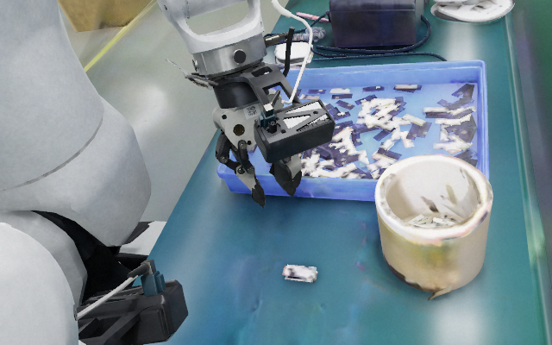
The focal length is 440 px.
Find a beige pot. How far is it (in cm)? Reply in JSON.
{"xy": [414, 196], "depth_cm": 48.3}
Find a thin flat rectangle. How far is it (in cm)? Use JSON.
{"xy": [301, 274], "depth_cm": 49.0}
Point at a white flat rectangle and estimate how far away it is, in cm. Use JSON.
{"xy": [331, 173], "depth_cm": 58.9}
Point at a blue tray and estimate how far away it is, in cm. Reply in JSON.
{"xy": [439, 83], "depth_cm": 66.8}
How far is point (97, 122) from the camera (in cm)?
60.2
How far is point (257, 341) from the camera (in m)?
0.459
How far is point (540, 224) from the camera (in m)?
0.470
